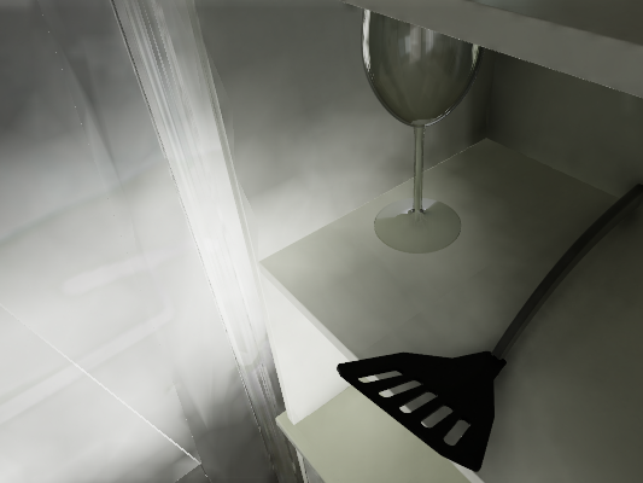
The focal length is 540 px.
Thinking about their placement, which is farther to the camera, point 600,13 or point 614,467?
point 614,467

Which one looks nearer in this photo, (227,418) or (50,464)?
(50,464)

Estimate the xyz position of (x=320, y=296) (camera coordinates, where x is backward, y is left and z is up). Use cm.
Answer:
(-41.7, 0.1, -4.2)

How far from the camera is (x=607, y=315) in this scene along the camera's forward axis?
1.234ft

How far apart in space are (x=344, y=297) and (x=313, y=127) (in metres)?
0.133

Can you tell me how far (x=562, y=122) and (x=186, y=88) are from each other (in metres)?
0.355

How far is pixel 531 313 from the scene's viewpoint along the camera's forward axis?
0.353 meters

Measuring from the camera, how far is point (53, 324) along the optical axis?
1.954ft

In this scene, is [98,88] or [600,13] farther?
[98,88]

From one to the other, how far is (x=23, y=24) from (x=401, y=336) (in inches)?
15.40

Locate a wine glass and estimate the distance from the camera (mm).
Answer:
[414, 88], 347 mm

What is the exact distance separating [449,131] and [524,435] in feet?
0.995

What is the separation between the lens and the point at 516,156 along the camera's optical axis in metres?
0.536

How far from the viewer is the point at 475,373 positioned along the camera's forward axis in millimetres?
323

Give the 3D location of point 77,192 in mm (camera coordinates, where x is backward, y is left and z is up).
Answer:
(-541, 242, 49)

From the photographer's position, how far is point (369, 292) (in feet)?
1.360

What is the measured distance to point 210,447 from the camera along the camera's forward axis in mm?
881

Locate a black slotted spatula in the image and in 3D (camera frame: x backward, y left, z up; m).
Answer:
[474,383], at (-0.313, -0.089, -0.082)

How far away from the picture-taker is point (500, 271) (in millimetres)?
419
